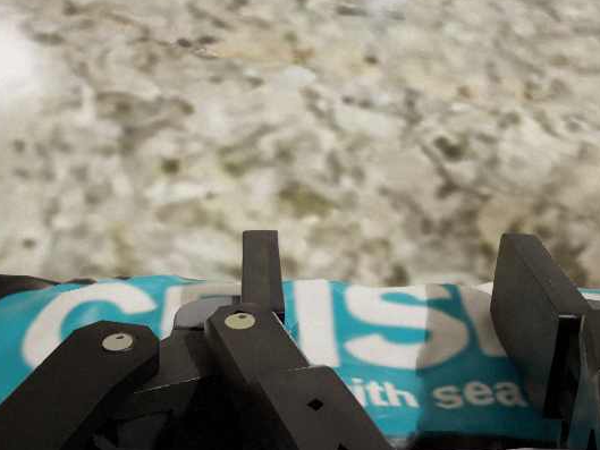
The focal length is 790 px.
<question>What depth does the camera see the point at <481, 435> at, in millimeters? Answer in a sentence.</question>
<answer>Along the camera's viewing axis, the point at <481, 435> is 144mm out.</answer>
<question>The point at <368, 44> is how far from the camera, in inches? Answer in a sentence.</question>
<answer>Looking through the camera, the point at <368, 44> is about 11.1in away.</answer>
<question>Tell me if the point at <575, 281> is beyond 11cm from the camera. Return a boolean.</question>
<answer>True</answer>
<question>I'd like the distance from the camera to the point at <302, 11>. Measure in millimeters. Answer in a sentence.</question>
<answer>The distance from the camera to the point at <302, 11> is 290mm.</answer>
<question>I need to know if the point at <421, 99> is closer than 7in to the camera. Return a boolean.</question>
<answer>False</answer>
